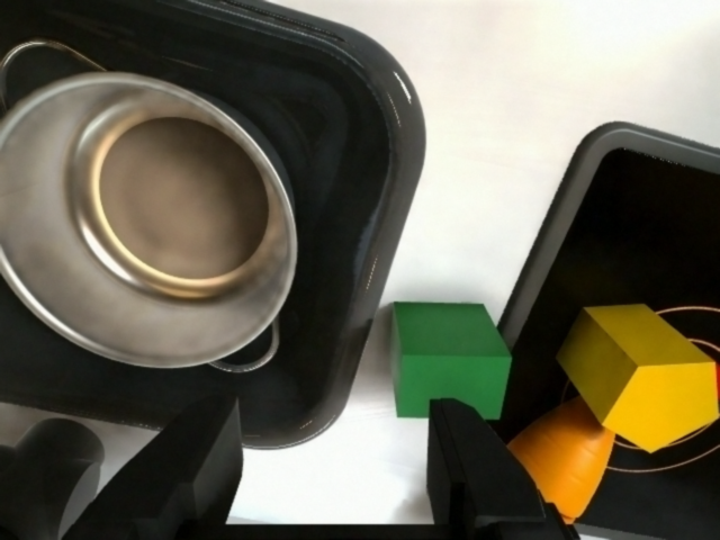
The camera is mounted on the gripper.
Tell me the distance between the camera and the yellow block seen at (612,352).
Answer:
0.161 m from the camera.
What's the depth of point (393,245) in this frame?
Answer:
0.171 m or so.
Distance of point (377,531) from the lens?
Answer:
0.089 m from the camera.
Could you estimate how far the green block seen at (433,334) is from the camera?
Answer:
Looks like 0.164 m.
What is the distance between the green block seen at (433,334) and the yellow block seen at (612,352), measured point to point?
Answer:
approx 0.063 m
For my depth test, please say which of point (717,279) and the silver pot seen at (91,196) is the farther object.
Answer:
The farther one is the silver pot seen at (91,196).
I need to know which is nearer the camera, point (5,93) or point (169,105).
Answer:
I'd say point (5,93).
